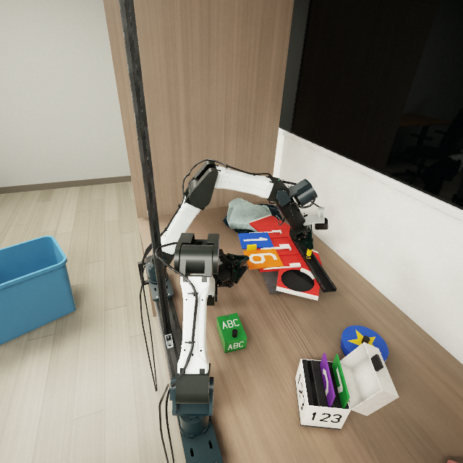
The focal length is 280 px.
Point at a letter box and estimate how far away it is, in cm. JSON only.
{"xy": [232, 329], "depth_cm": 83.8}
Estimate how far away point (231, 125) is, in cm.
139.7
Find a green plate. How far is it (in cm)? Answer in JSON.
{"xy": [340, 387], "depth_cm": 64.5}
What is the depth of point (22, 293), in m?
1.589
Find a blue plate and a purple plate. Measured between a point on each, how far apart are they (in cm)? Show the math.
Blue plate: at (251, 239), depth ≈ 112.0 cm
Purple plate: at (324, 364), depth ≈ 67.7 cm
Offset across the image ≈ 31.9 cm
Depth offset = 112.0 − 67.7 = 44.3 cm
Straight-line distance = √(offset across the image² + depth offset²) = √(31.9² + 44.3²) = 54.6 cm
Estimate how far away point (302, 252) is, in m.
1.048
